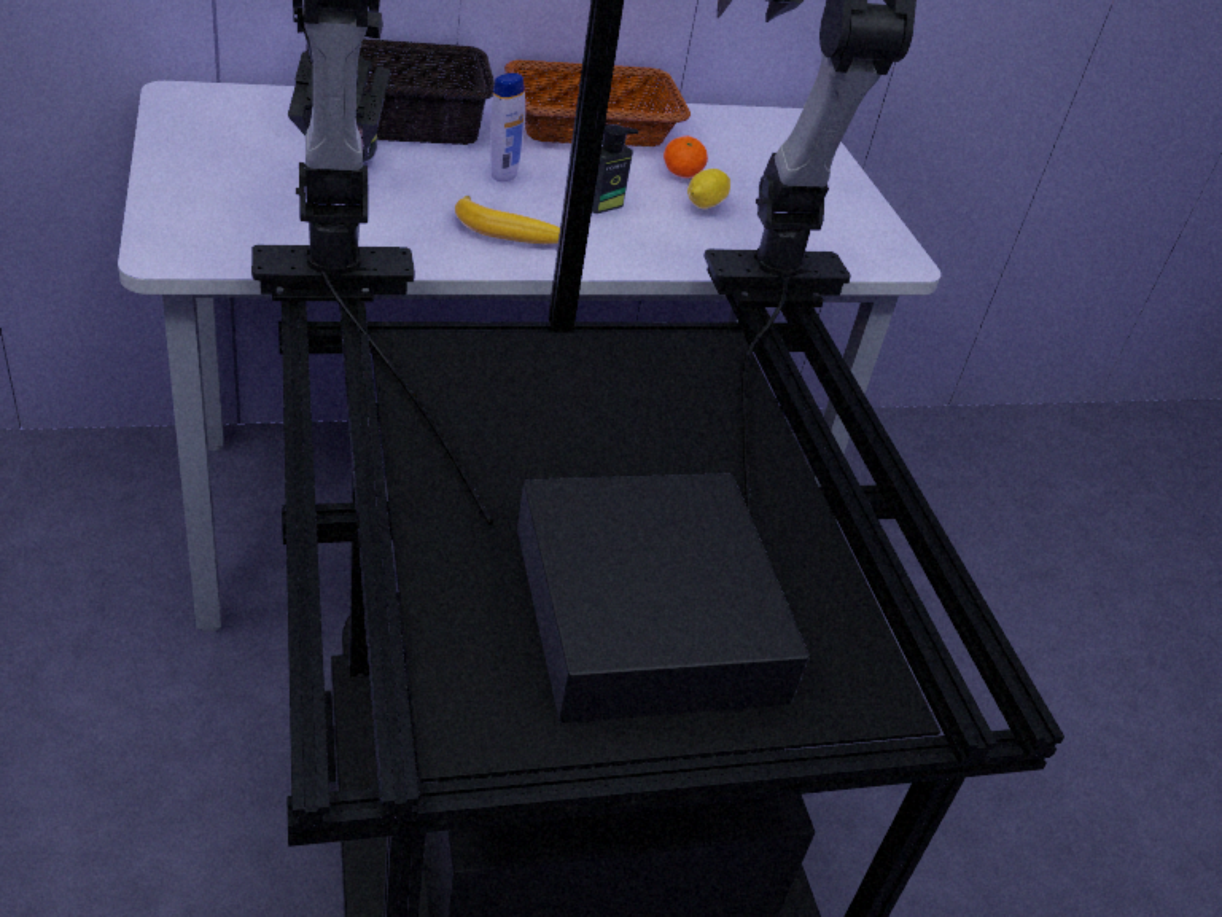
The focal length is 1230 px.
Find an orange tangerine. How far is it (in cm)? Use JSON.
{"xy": [689, 159], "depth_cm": 198.1}
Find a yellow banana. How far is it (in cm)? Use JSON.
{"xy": [502, 230], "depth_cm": 176.4}
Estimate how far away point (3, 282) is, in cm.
219.6
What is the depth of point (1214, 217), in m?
2.73
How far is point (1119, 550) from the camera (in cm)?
261.8
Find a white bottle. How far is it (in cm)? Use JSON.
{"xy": [505, 120], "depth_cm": 184.7}
